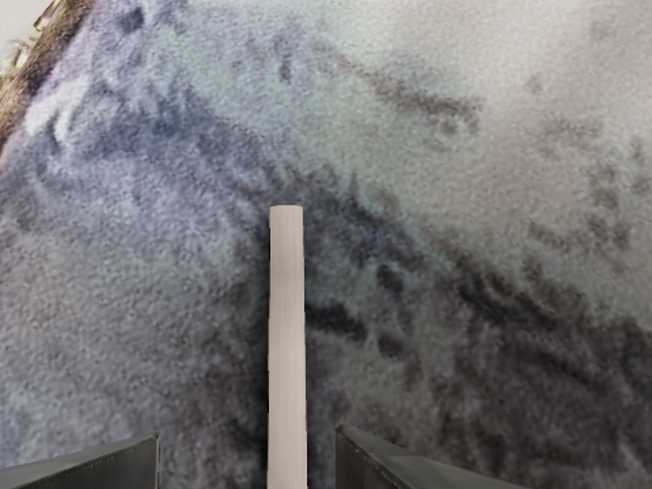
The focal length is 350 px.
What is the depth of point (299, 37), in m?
0.16
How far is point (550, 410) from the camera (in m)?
0.11
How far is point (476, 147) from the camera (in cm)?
14.0
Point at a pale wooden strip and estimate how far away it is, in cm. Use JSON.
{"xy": [283, 451], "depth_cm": 10.7}
